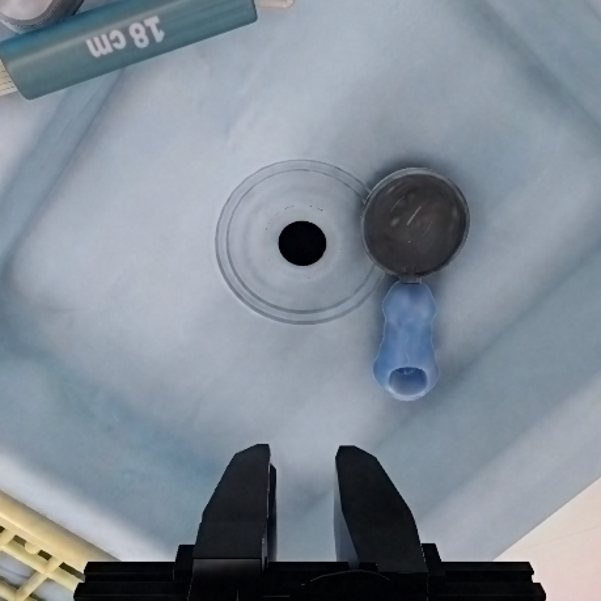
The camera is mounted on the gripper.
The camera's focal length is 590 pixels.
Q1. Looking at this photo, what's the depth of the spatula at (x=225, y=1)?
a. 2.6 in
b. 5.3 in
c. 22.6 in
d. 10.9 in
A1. b

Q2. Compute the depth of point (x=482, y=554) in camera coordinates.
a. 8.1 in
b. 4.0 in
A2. a

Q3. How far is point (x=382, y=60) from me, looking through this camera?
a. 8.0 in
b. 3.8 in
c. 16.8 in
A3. a

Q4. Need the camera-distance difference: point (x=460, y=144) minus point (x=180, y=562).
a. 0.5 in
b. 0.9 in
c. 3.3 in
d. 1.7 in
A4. c

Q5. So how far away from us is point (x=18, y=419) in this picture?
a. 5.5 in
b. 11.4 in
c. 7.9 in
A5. c

